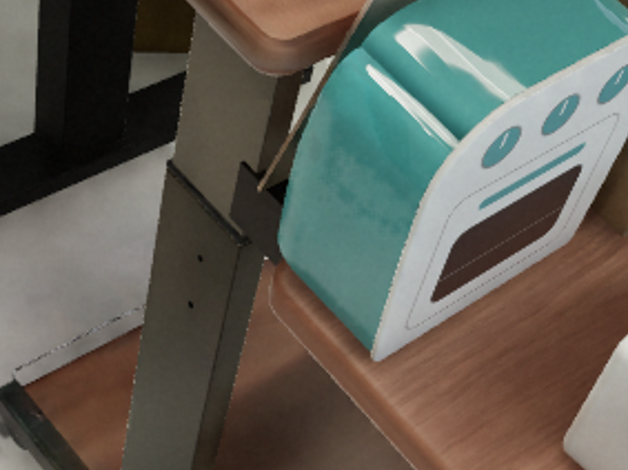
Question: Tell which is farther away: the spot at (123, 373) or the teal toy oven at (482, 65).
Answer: My answer is the spot at (123, 373).

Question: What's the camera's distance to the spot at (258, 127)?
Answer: I'd estimate 83.1 centimetres.

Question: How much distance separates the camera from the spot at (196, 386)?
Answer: 102.8 centimetres from the camera.

